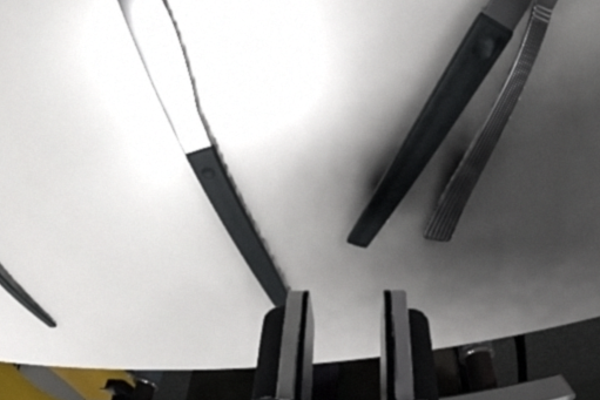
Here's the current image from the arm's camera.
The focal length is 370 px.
For the next grasp on the black-handled knife near [211, 174], shift left or shift right?
Answer: left
Does the TCP fall short of the black-handled knife near [211, 174] after 30 millimeters along its heading?
Answer: yes
Verify: TCP axis passes within 20 millimeters of the spot at [236, 155].
Answer: no
Please report the left/right offset of the spot at [123, 339] from the gripper.
Answer: 177 millimeters to the left
What distance is the spot at [123, 339] from the camera at?
Answer: 246 millimeters
